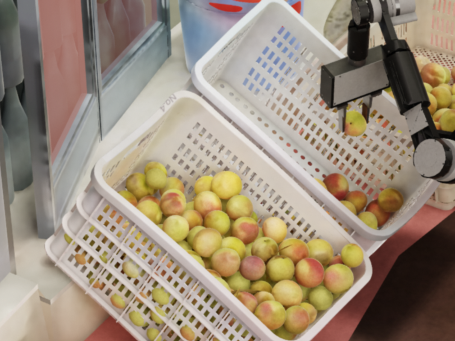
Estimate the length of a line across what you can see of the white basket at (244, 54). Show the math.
Actual size ~ 53.4 cm
Edges: (223, 36), (417, 211)
Size in the image = sqrt((417 - 223)**2 + (211 - 36)**2) = 261 px
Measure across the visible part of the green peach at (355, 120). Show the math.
Actual size ~ 5.2 cm
Edges: (354, 136), (357, 111)
Size in the image = sqrt((357 - 354)**2 + (136 - 111)**2) = 25 px
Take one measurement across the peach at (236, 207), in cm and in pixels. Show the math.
Actual size ~ 5.5 cm
Edges: (225, 210), (252, 203)
Size in the image = sqrt((252 - 225)**2 + (210 - 203)**2) = 28 px
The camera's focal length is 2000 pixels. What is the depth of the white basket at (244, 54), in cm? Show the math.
Depth = focal length * actual size / size in the image = 2000 * 53.4 / 261 = 409.2 cm
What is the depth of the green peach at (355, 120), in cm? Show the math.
Depth = focal length * actual size / size in the image = 2000 * 5.2 / 25 = 416.0 cm
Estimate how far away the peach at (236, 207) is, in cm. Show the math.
Depth = focal length * actual size / size in the image = 2000 * 5.5 / 28 = 392.9 cm
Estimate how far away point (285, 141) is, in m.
4.396
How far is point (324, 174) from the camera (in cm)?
439.0
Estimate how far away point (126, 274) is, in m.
3.875
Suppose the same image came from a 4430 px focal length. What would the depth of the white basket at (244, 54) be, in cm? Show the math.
Depth = focal length * actual size / size in the image = 4430 * 53.4 / 261 = 906.4 cm
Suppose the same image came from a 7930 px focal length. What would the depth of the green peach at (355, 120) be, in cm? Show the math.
Depth = focal length * actual size / size in the image = 7930 * 5.2 / 25 = 1649.4 cm
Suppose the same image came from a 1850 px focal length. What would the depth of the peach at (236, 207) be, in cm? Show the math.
Depth = focal length * actual size / size in the image = 1850 * 5.5 / 28 = 363.4 cm
